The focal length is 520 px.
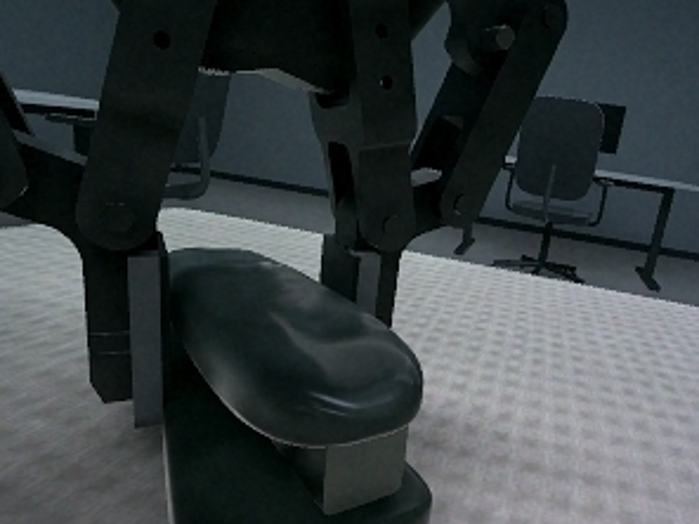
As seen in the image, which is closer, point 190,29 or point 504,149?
point 190,29

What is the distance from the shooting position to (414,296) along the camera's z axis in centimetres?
24.4

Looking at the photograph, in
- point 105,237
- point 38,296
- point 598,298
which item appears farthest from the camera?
point 598,298

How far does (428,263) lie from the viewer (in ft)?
1.016

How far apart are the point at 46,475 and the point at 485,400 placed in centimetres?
10.5

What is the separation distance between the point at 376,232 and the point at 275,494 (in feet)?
0.187

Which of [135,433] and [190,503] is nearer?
[190,503]

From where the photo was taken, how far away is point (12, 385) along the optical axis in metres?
0.145

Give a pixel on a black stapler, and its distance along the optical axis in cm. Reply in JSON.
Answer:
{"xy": [296, 359], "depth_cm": 8.0}

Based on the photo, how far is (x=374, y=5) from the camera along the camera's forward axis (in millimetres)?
99

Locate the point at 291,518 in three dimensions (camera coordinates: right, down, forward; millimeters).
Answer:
(-8, 39, 80)

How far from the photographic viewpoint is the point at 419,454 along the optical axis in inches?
4.81

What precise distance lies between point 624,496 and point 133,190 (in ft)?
0.393

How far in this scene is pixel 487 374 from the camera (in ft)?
0.548

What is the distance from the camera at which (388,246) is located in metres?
0.119

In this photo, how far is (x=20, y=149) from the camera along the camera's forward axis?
0.311ft

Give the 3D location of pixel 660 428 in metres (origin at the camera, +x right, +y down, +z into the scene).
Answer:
(0.092, 0.049, 0.138)

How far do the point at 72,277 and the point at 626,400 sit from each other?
0.700ft
